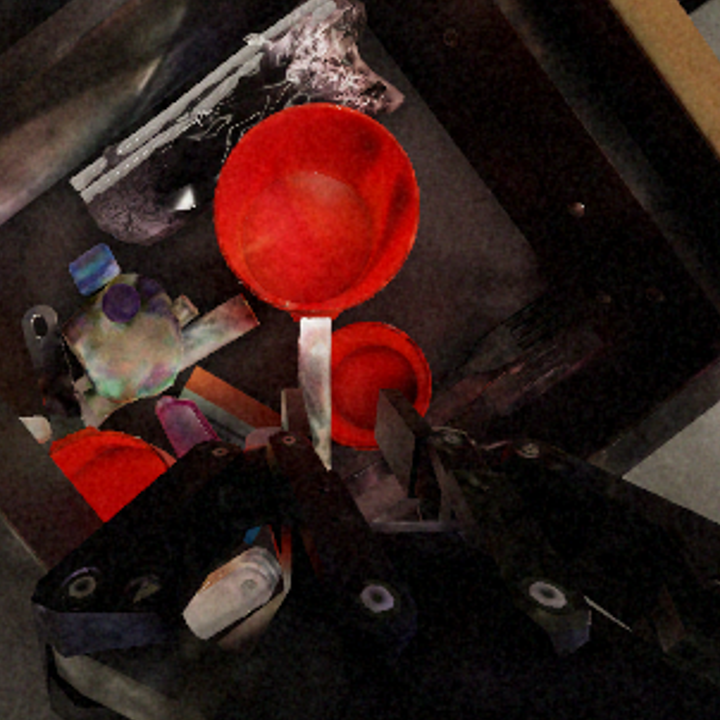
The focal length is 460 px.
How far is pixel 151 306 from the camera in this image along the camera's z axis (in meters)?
0.207

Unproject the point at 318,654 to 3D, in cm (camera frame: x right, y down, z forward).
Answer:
(-0.9, 4.3, 6.9)

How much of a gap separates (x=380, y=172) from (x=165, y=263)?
0.388 feet

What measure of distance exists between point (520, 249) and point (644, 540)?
0.198 m

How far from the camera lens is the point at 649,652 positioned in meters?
0.083

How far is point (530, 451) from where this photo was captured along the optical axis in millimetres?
131

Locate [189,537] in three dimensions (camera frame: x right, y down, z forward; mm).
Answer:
(-41, 39, 95)

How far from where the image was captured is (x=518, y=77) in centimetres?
20.9

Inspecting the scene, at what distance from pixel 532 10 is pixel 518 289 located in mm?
129

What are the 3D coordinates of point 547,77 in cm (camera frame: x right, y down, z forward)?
(6.3, -11.1, 20.0)

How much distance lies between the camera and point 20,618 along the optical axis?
9.6 centimetres

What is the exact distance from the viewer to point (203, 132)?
0.210 m

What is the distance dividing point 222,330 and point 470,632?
0.574ft

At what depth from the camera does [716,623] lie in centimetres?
9.2

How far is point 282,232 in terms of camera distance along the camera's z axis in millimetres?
237

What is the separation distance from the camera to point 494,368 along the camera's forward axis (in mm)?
277
